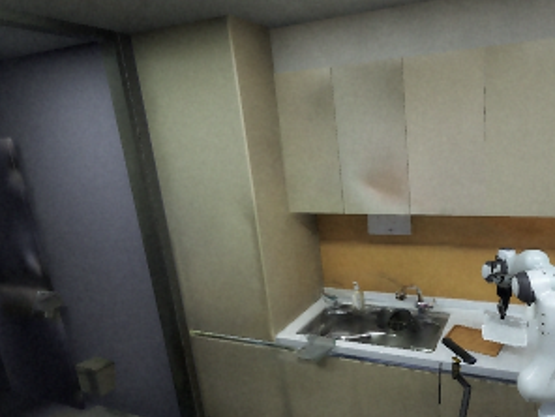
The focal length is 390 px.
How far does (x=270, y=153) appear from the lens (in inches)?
93.19

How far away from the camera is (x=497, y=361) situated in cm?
166.7

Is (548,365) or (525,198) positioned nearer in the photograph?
(548,365)

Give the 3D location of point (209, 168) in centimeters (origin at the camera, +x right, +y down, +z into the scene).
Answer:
(-33.5, -22.4, 240.2)

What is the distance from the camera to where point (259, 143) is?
7.509 feet

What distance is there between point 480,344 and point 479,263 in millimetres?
530

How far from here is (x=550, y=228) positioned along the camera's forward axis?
1862 mm

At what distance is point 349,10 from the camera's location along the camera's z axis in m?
1.991

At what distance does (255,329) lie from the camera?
2.481m

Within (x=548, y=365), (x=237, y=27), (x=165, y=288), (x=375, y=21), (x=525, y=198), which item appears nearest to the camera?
(x=548, y=365)

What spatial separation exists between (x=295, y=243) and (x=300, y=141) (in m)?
0.648

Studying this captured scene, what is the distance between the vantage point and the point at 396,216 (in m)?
2.414

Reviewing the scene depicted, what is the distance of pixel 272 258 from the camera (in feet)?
7.822

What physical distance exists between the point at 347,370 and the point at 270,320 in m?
0.541

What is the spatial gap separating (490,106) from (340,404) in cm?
184.1

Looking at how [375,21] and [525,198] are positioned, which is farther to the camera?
[375,21]

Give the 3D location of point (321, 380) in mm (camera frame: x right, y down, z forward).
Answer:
(274, 998, 2270)
